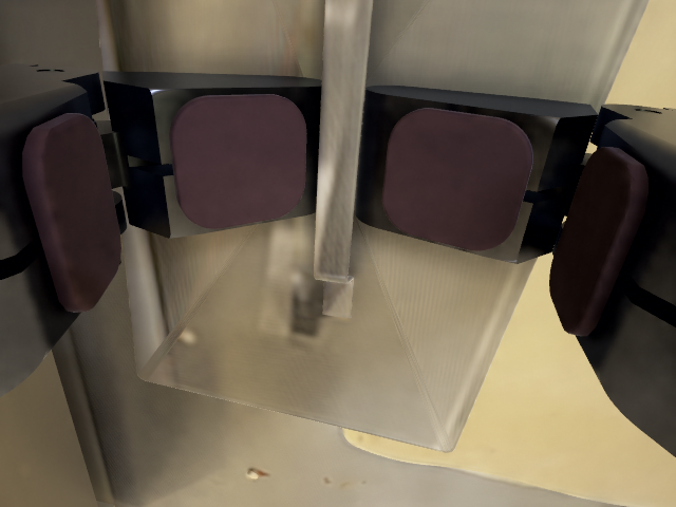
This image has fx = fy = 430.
**What distance separates the spot at pixel (118, 50) from the camera?**
123 mm

**How far back from the lens is the spot at pixel (552, 389)?**
237 mm

**Find the distance between the spot at pixel (118, 50) and the spot at pixel (552, 389).**
252 mm

**Between the spot at pixel (623, 161) and the spot at pixel (295, 225), which is nearer the lens?**
the spot at pixel (623, 161)

